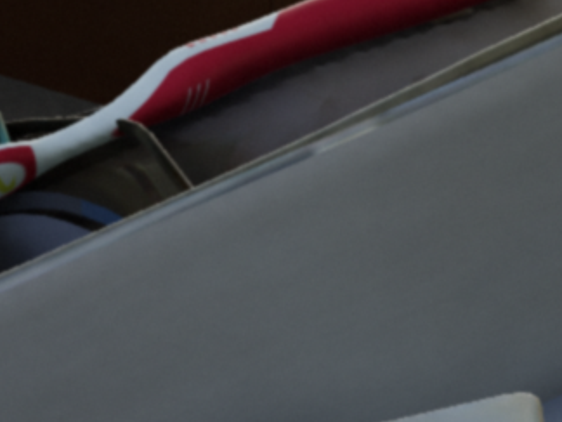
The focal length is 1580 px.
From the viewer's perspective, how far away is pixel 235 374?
0.668 feet

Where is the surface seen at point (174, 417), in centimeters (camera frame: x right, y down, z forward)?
(-1.3, 2.6, 20.2)

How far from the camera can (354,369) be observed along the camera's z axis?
20.9 cm

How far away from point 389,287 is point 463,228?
0.043ft

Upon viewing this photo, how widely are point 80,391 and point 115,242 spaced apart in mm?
19

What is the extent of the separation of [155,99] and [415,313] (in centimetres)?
12.8

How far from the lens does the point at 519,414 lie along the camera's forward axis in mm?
160

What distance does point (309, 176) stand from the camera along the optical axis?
0.660 ft

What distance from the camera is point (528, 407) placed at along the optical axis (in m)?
0.161

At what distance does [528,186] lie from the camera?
21.4 centimetres

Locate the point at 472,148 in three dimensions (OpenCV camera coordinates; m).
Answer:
(0.026, -0.008, 0.209)

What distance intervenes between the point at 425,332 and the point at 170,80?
13.1cm

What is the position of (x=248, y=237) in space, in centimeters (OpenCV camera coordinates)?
(-0.4, 0.3, 20.0)

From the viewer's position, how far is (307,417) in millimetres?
208

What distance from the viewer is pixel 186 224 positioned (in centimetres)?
19.7

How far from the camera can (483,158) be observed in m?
0.210
